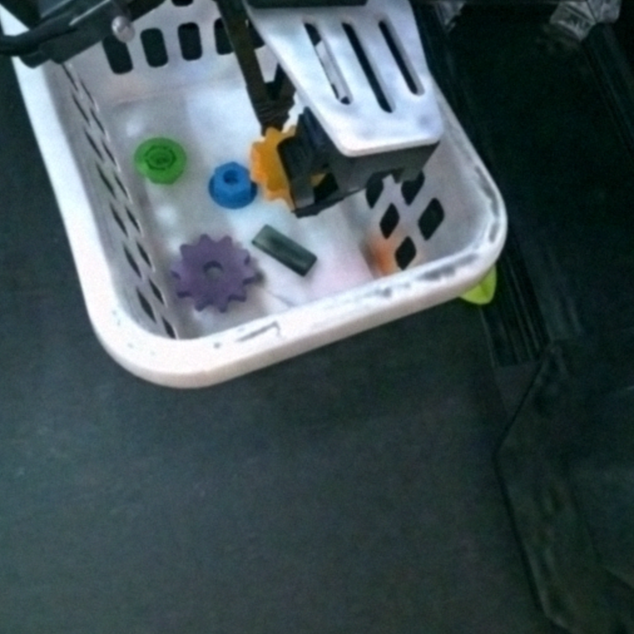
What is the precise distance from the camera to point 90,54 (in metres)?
0.32

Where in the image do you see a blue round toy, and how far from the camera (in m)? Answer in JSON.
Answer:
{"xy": [219, 179], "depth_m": 0.329}

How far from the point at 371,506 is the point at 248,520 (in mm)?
75

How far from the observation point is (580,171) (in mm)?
401

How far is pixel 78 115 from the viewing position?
0.25m

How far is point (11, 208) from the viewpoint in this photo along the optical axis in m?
0.33

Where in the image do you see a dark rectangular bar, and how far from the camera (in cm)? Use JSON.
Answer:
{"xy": [276, 248], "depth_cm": 32.2}

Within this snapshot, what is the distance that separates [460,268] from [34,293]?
0.26 metres

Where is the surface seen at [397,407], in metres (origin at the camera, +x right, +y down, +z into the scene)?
(0.054, 0.061, 0.305)

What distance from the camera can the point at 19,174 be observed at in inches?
13.21

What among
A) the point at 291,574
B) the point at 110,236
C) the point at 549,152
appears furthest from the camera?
the point at 549,152

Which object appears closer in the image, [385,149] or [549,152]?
[385,149]

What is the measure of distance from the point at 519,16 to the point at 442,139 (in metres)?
0.30

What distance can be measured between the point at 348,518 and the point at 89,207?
218mm

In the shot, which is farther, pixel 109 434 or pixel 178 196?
pixel 178 196

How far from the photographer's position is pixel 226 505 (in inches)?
10.69

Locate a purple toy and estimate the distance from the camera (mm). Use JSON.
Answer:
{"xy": [226, 254], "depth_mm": 313}

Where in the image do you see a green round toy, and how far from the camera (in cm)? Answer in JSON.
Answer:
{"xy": [153, 148], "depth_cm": 33.5}

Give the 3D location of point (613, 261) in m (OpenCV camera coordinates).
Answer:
(0.239, -0.044, 0.371)

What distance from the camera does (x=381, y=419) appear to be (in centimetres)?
30.1

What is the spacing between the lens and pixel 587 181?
1.304ft
